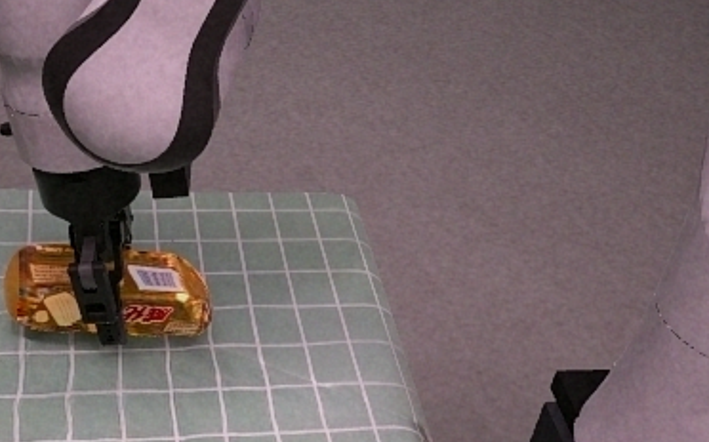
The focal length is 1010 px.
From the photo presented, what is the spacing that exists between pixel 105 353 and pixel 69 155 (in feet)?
0.645

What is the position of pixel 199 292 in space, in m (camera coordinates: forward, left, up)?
(0.793, 0.123, -0.057)

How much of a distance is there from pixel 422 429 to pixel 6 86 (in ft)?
1.315

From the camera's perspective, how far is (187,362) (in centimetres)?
79.7

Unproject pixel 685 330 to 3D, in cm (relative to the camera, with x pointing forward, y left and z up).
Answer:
(66.9, -21.3, -7.1)

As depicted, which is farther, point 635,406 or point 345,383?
point 345,383

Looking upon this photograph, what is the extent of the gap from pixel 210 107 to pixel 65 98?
7.8 cm

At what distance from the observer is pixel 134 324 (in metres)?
0.779

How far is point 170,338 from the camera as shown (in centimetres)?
81.6

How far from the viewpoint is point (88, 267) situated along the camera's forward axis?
69.6 centimetres

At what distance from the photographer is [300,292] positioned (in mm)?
887

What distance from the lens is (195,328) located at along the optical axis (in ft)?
2.592

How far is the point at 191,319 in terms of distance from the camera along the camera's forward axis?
78.1 cm

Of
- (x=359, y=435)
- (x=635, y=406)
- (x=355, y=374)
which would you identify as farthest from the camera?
(x=355, y=374)

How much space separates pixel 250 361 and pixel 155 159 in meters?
0.298

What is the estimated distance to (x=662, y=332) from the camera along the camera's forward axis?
688 millimetres

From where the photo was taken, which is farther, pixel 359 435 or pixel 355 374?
pixel 355 374
